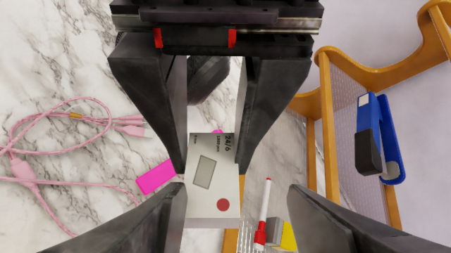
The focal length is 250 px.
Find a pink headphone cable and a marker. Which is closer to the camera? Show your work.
Pink headphone cable: pixel (20, 175), depth ≈ 25.6 cm
Marker: pixel (266, 190), depth ≈ 40.2 cm
Comparison: 25.6 < 40.2
Closer: pink headphone cable
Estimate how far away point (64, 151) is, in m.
0.285
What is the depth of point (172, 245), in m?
0.094
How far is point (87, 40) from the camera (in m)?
0.359
